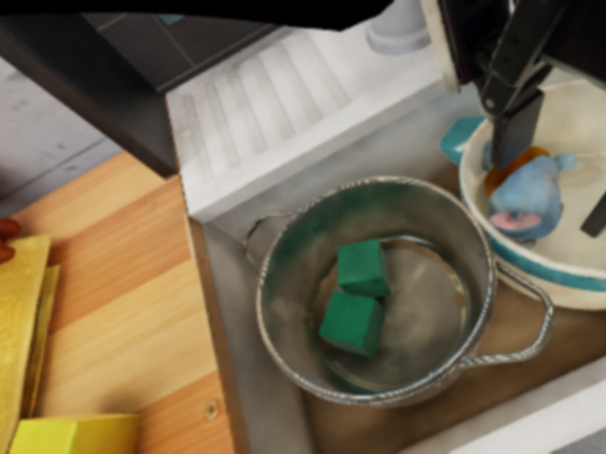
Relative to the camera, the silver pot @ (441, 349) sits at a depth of 19.2 cm.
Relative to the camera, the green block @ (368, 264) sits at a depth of 21.0 cm.
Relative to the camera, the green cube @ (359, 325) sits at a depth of 19.1 cm.
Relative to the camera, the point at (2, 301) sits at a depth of 19.9 cm.
